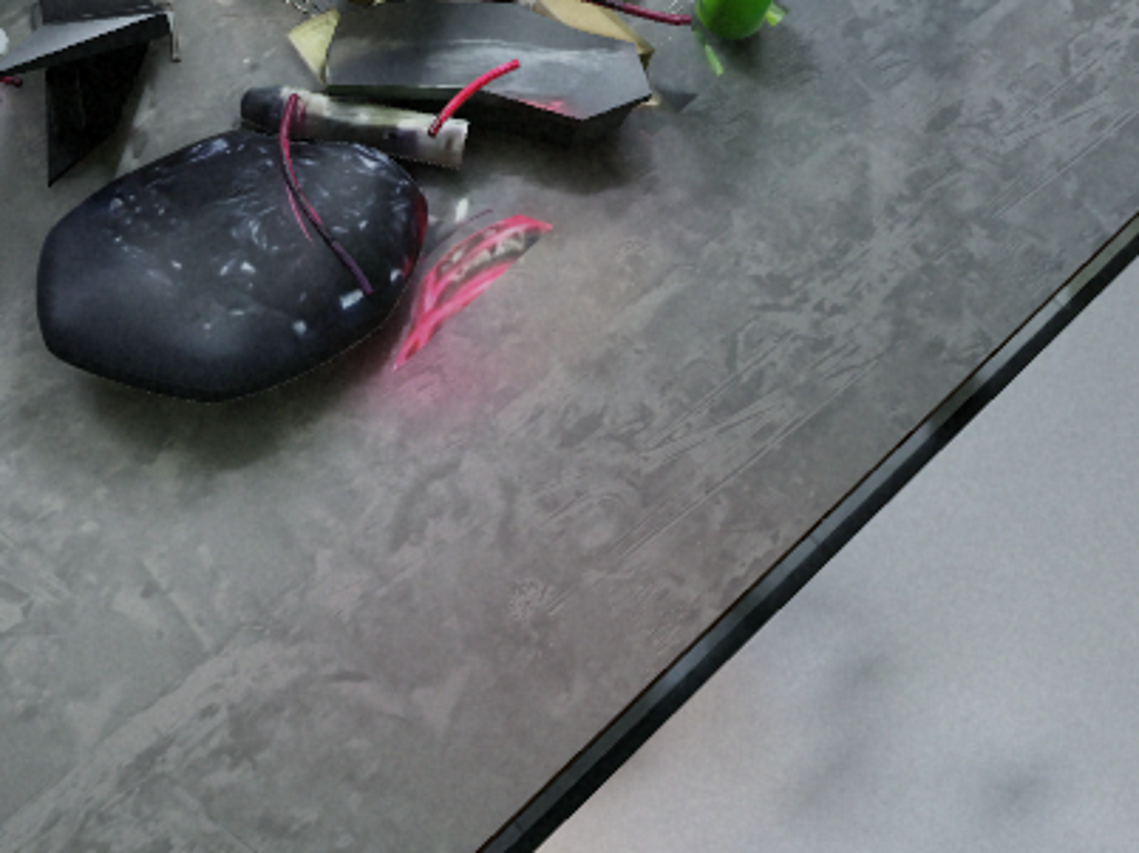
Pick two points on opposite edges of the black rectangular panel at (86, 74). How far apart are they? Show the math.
Physical span ≈ 7.2 cm
Edges: (28, 36), (127, 101)
Span in pixels = √((127 - 28)² + (101 - 36)²) = 118 px
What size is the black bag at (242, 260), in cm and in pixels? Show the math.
Physical span ≈ 22.8 cm
Edges: (48, 351), (415, 181)
Span in pixels = √((415 - 48)² + (351 - 181)²) = 404 px
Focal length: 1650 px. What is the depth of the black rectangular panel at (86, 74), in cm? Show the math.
Depth = focal length · physical span / span in pixels = 1650 · 7.2 / 118 = 100.7 cm
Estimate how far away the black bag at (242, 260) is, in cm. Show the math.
Depth = focal length · physical span / span in pixels = 1650 · 22.8 / 404 = 93.1 cm
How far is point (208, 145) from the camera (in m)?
0.965
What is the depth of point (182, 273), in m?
0.902
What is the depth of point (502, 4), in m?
1.020
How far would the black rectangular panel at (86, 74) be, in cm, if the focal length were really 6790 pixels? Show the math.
Depth = focal length · physical span / span in pixels = 6790 · 7.2 / 118 = 414.3 cm
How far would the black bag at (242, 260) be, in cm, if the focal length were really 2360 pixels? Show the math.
Depth = focal length · physical span / span in pixels = 2360 · 22.8 / 404 = 133.2 cm
